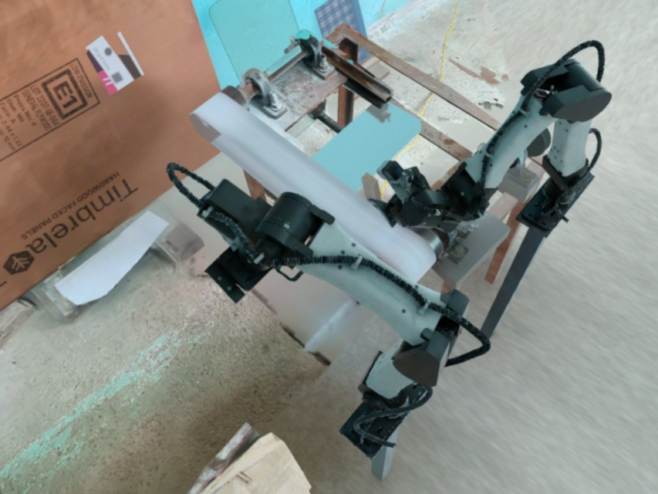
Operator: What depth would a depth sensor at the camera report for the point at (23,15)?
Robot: ~1.57 meters
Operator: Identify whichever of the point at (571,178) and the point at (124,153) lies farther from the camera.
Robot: the point at (124,153)
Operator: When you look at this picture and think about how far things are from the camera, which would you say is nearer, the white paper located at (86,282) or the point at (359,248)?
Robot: the point at (359,248)
